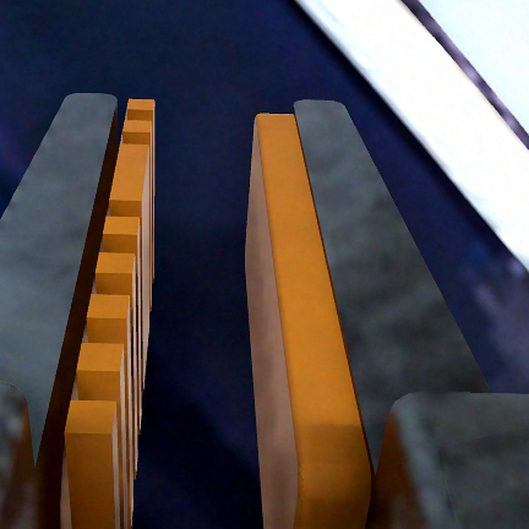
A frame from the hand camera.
Pixel [45, 88] closer than 7 cm to the fingertips?
yes
